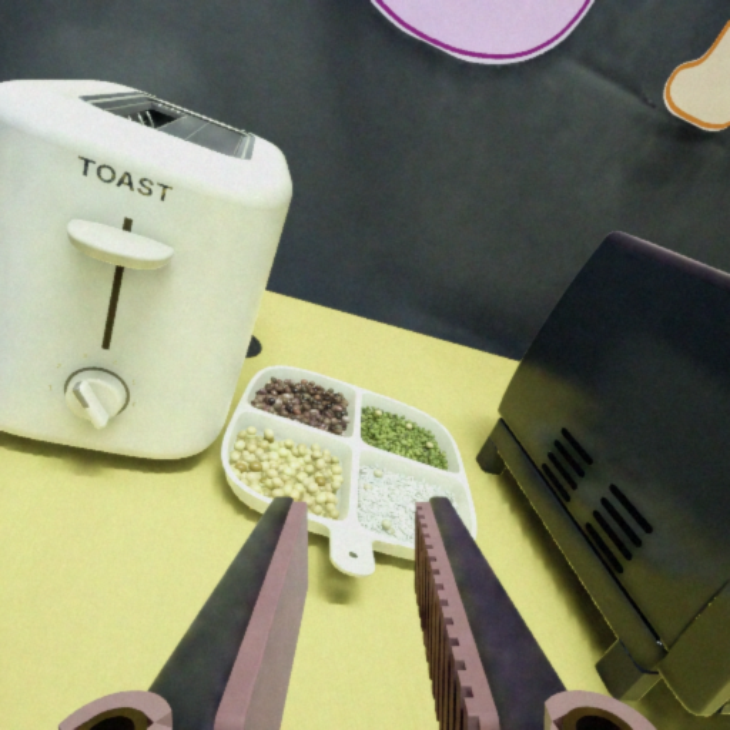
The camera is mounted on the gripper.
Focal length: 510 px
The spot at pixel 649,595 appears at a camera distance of 25.5 cm.
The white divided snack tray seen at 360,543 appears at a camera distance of 25.7 cm.
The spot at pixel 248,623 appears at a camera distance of 6.6 cm.
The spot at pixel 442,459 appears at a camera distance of 38.5 cm.
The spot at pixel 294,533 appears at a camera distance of 9.1 cm.
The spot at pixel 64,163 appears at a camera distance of 19.8 cm.
